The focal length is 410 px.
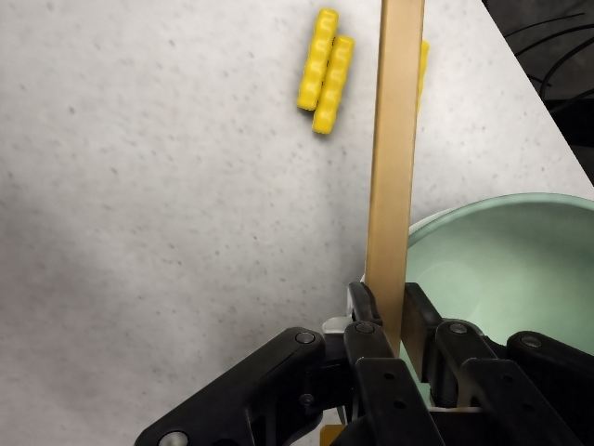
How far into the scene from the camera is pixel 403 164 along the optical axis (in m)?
0.148

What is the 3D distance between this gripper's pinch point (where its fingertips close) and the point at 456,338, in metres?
0.052

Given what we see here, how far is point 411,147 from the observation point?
0.146 meters

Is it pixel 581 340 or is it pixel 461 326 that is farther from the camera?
pixel 581 340

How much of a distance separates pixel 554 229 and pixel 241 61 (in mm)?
194

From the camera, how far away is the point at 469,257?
262 mm

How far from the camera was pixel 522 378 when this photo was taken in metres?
0.092

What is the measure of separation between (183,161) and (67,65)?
81mm

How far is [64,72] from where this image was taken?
9.19 inches

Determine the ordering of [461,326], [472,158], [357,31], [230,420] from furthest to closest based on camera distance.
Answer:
[472,158]
[357,31]
[461,326]
[230,420]

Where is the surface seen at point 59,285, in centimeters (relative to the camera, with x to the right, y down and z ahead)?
(-15.3, 4.1, 26.8)

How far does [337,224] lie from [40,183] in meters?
0.183

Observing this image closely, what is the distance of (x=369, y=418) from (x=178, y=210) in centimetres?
20.1

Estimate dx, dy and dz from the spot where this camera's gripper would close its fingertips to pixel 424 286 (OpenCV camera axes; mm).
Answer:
(49, 9, 100)

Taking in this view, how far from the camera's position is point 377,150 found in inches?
5.78

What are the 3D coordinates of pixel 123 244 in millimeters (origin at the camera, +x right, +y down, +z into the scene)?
(-110, 14, 262)

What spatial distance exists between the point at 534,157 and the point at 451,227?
0.070 meters

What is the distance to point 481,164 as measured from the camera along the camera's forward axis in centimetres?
25.5

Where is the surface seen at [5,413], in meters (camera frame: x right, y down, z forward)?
(-0.206, 0.135, 0.292)

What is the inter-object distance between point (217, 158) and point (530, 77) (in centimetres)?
111.9

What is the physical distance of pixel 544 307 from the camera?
0.837ft

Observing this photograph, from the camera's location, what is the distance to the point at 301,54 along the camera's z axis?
0.771 feet

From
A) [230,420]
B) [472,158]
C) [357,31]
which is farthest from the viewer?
[472,158]

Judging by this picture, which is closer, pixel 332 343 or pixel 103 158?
pixel 332 343

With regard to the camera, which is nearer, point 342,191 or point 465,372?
point 465,372

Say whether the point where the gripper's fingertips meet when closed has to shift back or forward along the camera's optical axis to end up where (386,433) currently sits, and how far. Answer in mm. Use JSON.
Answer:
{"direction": "back", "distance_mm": 93}

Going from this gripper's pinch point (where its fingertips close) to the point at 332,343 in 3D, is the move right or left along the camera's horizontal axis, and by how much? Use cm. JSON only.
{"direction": "left", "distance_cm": 2.3}
